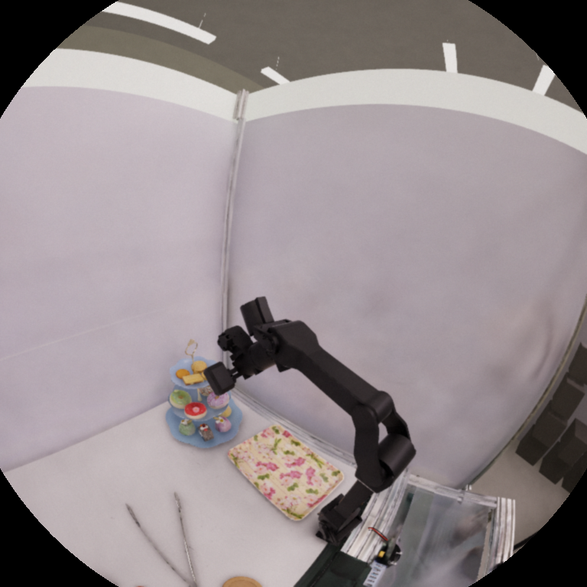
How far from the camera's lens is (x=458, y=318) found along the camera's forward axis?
1.408ft

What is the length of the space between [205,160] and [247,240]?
0.299m

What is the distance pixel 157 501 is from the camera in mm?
364

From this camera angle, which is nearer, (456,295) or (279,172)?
(456,295)

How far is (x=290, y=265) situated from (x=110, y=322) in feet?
1.789

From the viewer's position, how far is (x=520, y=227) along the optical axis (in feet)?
1.012

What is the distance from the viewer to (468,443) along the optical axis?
432 mm

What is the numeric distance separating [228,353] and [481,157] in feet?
3.389

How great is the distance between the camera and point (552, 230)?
0.260 m

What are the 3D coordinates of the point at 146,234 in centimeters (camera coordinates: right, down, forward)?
(-40.7, -16.4, 55.0)

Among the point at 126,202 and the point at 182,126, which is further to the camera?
the point at 182,126

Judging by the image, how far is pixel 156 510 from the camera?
1.097ft

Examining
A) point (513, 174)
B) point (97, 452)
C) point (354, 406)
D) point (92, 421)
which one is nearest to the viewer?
point (354, 406)

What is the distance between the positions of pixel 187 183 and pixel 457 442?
3.570 ft

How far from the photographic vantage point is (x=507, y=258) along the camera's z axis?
0.342 m

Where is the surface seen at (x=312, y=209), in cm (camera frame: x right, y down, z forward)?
(4.8, -21.8, 58.1)

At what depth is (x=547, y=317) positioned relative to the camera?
0.966 ft
